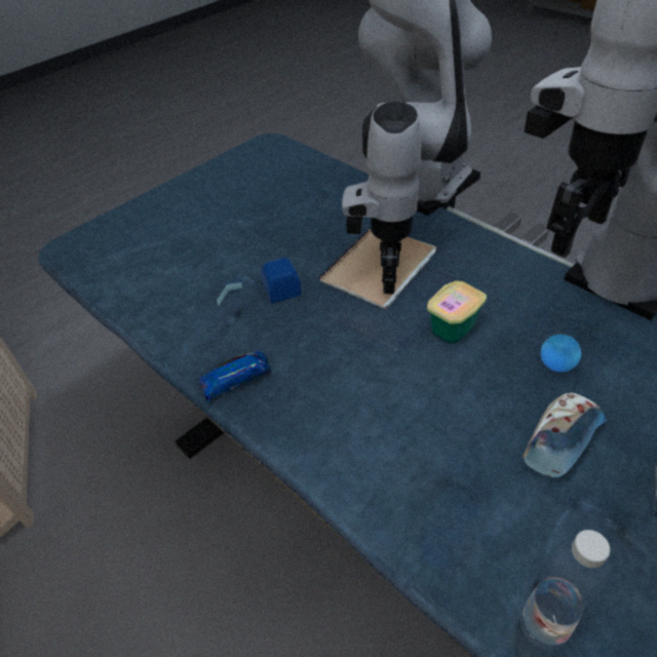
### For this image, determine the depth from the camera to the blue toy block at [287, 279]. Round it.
Roughly 44 in.

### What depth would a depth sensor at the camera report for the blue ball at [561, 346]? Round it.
Roughly 37 in.

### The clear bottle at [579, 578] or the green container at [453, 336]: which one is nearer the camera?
The clear bottle is nearer.

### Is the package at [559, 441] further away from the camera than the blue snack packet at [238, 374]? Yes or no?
no

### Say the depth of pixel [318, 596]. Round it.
58 in or so.

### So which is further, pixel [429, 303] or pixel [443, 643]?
Pixel [443, 643] is further.

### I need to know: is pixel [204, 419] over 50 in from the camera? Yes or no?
yes

